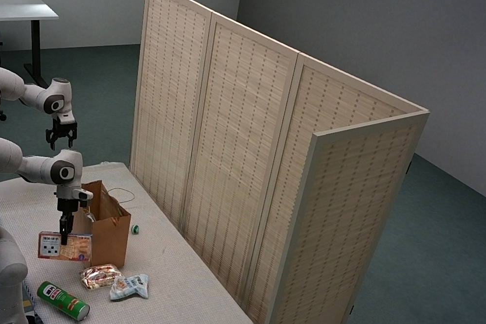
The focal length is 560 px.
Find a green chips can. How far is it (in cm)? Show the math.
Pixel: (70, 306)
Endpoints: (39, 287), (87, 315)
Size in the image = √((87 − 39)² + (315 − 287)²) = 56 px
True size ≈ 21.1 cm
Depth = focal length × true size / size in the image = 560 × 21.1 / 56 = 211.0 cm
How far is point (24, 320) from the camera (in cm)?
197.4
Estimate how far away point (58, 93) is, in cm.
238.0
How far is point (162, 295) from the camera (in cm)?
224.1
